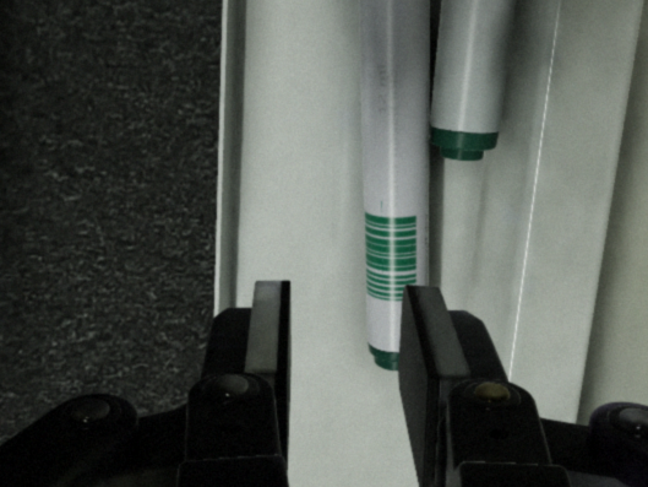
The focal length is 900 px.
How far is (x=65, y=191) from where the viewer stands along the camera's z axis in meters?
0.879

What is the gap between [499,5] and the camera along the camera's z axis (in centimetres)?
21.9

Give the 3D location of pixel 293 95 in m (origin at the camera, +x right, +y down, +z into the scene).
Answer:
(-0.008, -0.038, 0.230)

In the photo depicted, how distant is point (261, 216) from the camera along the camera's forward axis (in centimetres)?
23.7

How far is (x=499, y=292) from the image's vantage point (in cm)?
24.3

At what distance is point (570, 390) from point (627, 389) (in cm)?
49.1

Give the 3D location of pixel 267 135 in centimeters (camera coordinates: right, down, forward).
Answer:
(-1.4, -2.8, 23.1)

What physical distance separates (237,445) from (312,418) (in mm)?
152

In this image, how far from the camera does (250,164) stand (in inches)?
9.15

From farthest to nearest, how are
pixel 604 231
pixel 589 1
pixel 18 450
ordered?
pixel 604 231 > pixel 589 1 > pixel 18 450

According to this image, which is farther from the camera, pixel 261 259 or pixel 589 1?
pixel 261 259

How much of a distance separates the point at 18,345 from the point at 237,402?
2.792ft

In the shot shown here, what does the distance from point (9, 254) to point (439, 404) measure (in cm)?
81.8

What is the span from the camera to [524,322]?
9.32 inches

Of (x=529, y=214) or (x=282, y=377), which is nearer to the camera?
(x=282, y=377)

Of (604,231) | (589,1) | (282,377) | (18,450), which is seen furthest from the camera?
(604,231)

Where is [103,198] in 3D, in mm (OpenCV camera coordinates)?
(-219, -45, 890)

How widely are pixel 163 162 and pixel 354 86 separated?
0.682 meters

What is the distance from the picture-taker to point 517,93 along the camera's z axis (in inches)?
9.07

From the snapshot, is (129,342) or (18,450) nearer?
(18,450)

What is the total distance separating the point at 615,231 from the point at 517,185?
517mm

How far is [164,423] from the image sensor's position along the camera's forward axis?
126mm

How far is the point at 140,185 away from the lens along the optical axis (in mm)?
895
